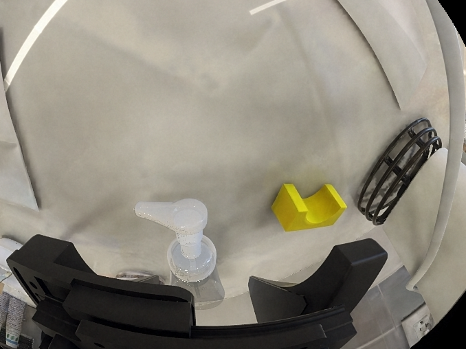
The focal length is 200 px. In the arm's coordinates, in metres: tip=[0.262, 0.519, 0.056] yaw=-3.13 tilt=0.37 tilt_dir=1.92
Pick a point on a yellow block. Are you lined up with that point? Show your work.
Yellow block: at (311, 207)
Where the gripper would land: (202, 269)
Gap right in the picture ≈ 0.108 m
Gap up in the picture ≈ 0.029 m
Picture right, in the arm's axes = (cos(yaw), sin(yaw)) = (cos(-3.13), sin(-3.13)) = (-1.000, -0.012)
Picture up, in the arm's axes = (-sin(yaw), cos(yaw)) = (0.012, -1.000)
Move = gap right · picture right + gap up · picture up = 0.108 · (-1.000, -0.012) + 0.029 · (0.012, -1.000) = (-0.108, -0.030) m
Goal = tip + move = (0.262, 0.519) + (-0.108, -0.030) = (0.154, 0.489) m
Distance to move = √((-0.108)² + (-0.030)²) = 0.112 m
Lined up (within 0.02 m)? 0.112 ≥ 0.02, so no
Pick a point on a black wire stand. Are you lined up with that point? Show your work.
Black wire stand: at (414, 139)
Where the gripper would land: (202, 269)
Gap right in the picture ≈ 0.224 m
Gap up in the picture ≈ 0.111 m
Picture right, in the arm's axes = (cos(yaw), sin(yaw)) = (cos(-3.13), sin(-3.13)) = (-1.000, -0.012)
Picture up, in the arm's axes = (-sin(yaw), cos(yaw)) = (0.012, -1.000)
Move = gap right · picture right + gap up · picture up = 0.224 · (-1.000, -0.012) + 0.111 · (0.012, -1.000) = (-0.223, -0.114) m
Goal = tip + move = (0.262, 0.519) + (-0.223, -0.114) = (0.039, 0.405) m
Distance to move = √((-0.223)² + (-0.114)²) = 0.250 m
Lined up (within 0.02 m)? 0.250 ≥ 0.02, so no
